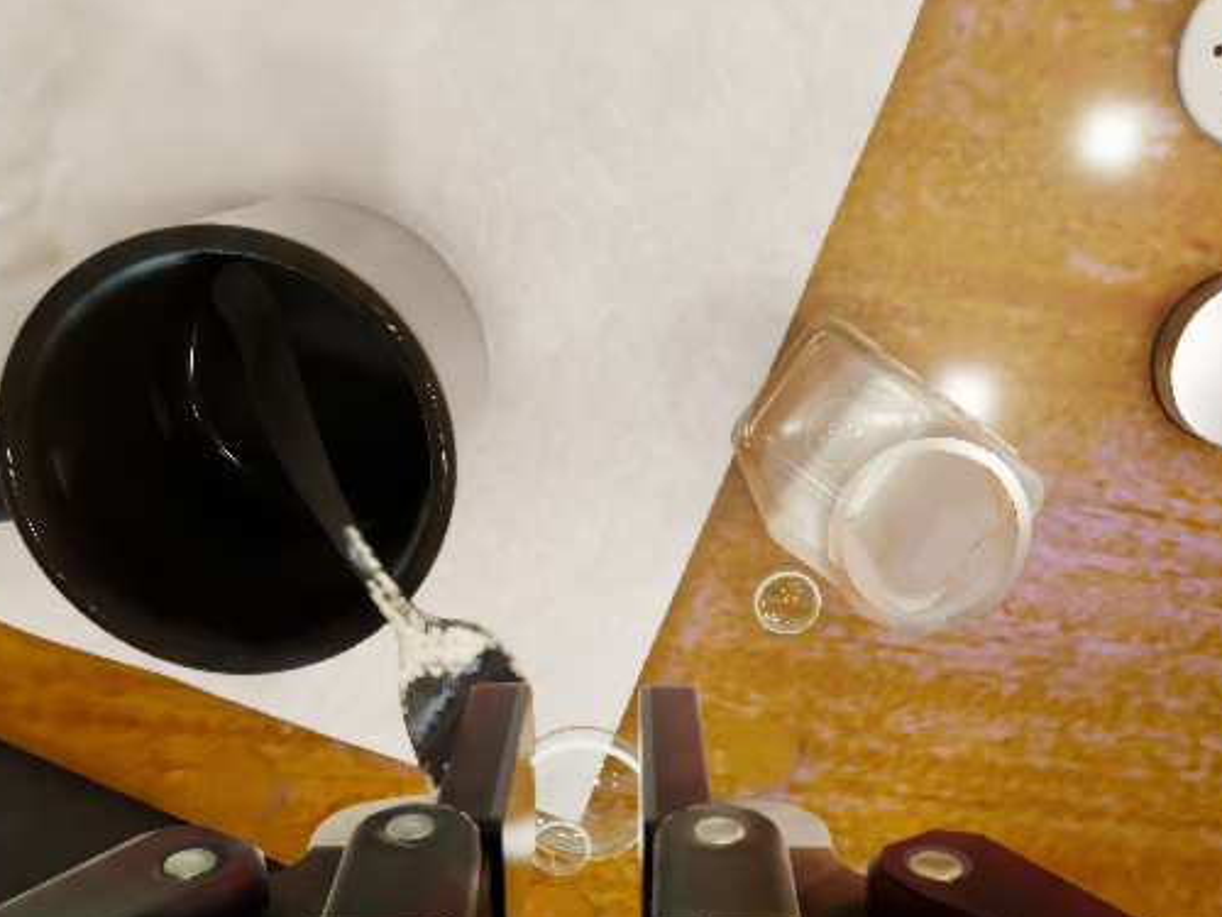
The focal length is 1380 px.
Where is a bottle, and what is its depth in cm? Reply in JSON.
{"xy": [871, 524], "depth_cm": 33.8}
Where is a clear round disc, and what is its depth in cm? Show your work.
Position in the image: (602, 786)
Edge pixels: (584, 726), (584, 858)
Size in pixels = 858 - 726 = 132 px
Real size ~ 1.7 cm
Distance from the camera = focal length * real size / size in pixels = 1380 * 1.7 / 132 = 17.8 cm
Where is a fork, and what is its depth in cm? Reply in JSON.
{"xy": [436, 661], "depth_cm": 24.7}
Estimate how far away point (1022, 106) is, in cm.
32.3
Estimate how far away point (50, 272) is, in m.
0.329
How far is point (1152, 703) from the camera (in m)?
0.377
